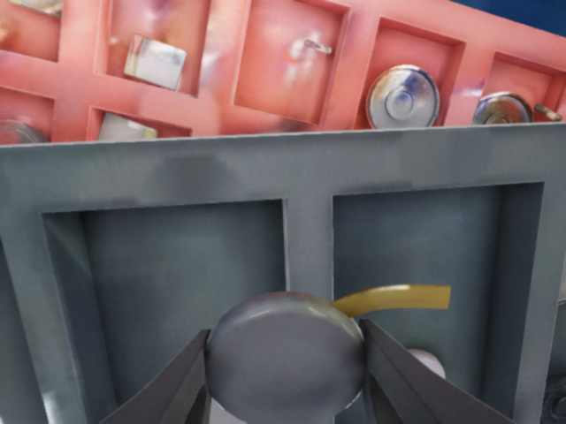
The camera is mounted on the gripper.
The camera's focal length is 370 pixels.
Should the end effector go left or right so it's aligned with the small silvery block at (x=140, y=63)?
left
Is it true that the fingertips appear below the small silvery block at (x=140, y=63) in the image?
yes
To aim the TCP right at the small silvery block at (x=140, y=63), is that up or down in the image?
up
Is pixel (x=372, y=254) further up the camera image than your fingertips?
yes
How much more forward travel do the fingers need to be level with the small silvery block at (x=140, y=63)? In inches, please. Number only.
5.3
